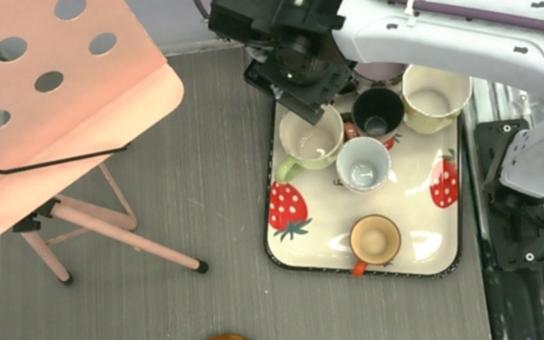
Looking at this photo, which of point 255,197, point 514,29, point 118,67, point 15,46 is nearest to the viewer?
point 514,29

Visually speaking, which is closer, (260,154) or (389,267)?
(389,267)

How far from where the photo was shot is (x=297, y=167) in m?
0.800

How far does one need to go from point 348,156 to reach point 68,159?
1.525 ft

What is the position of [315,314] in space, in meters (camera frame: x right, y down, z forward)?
(0.059, 0.198, 0.789)

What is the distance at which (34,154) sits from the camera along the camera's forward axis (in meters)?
0.421

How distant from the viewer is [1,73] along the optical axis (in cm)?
34.1

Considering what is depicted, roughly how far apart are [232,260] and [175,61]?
32.2 centimetres

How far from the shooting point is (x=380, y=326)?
774mm

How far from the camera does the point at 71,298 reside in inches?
33.09

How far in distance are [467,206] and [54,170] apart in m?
0.566

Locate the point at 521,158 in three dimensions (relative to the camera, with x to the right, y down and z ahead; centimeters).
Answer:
(24.9, -1.1, 57.7)

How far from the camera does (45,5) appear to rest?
1.050 feet

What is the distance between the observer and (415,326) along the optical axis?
0.768 meters

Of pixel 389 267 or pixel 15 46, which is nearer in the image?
pixel 389 267

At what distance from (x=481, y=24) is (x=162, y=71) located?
23.0 centimetres

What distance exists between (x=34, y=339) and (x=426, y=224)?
58.8 cm

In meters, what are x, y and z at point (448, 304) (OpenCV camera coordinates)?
(0.234, 0.179, 0.768)

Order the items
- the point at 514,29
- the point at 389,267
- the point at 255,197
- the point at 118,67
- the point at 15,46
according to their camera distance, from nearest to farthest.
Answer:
the point at 514,29 < the point at 118,67 < the point at 389,267 < the point at 255,197 < the point at 15,46

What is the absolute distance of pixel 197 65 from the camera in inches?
34.82

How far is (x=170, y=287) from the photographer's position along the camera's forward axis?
823 millimetres

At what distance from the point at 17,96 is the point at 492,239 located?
62.5 cm

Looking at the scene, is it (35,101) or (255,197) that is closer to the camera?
(35,101)
